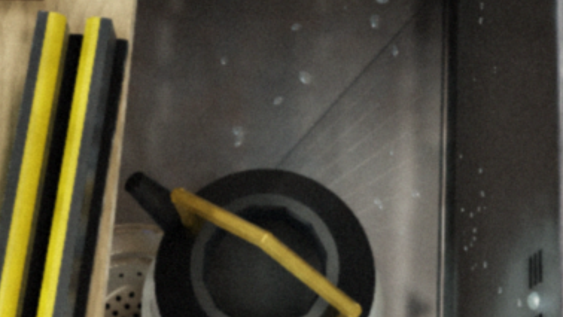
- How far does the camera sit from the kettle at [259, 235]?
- approximately 416 mm
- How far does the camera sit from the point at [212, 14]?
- approximately 650 mm
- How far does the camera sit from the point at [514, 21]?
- approximately 504 mm
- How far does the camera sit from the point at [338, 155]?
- approximately 631 mm
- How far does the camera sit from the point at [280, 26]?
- approximately 650 mm
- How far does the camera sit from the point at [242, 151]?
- approximately 630 mm
